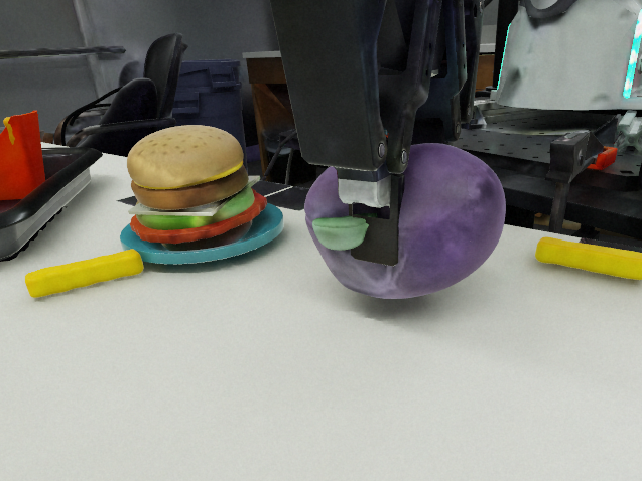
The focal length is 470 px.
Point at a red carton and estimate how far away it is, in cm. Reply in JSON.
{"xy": [3, 177], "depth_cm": 38.6}
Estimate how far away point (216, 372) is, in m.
0.180
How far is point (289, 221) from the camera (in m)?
0.335
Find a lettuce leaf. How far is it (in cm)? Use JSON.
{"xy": [178, 223], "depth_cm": 26.4}
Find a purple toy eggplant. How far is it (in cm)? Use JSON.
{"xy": [458, 209], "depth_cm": 17.7}
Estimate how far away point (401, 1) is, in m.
0.156
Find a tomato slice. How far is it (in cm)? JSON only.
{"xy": [210, 228], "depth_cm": 26.4}
